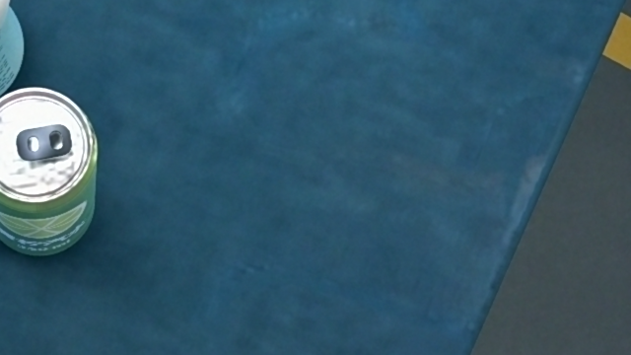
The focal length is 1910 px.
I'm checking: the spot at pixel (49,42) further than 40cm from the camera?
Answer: Yes
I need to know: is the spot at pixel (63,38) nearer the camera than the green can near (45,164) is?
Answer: No
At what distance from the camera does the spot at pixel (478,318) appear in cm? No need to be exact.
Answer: 100cm
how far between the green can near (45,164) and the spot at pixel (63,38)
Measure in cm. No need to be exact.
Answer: 17cm
